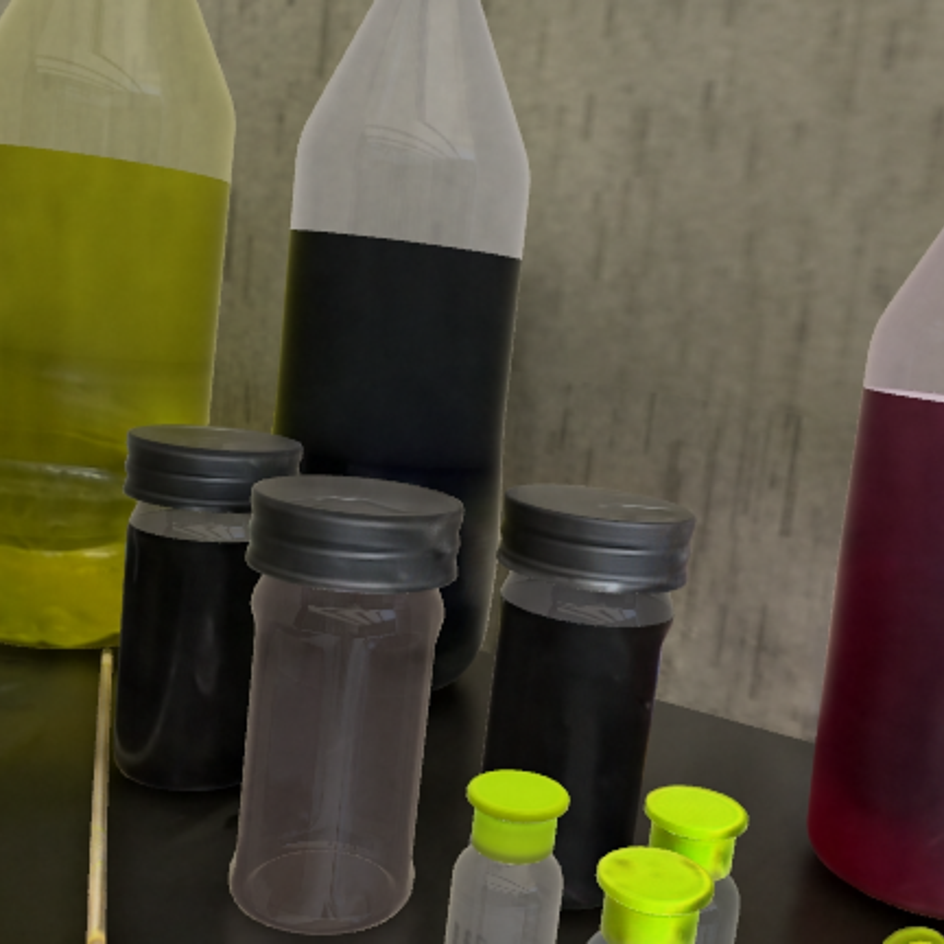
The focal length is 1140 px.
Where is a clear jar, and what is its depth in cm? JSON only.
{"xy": [337, 689], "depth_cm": 23.0}
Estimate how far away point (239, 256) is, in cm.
49.9
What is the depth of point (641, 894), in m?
0.154
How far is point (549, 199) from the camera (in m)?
0.430
